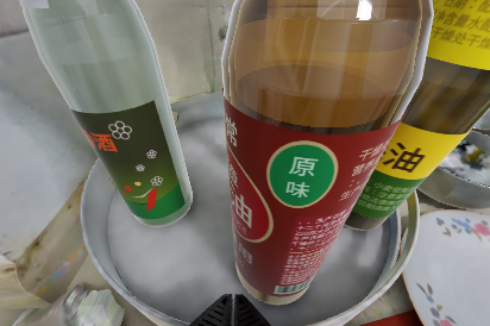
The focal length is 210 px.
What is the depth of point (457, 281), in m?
0.173
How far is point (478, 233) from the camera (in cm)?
19.8
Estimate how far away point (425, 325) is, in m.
0.142
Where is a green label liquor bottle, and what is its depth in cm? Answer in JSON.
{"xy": [94, 54], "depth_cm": 9.9}
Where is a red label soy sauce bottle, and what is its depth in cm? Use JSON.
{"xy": [326, 116], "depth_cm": 5.0}
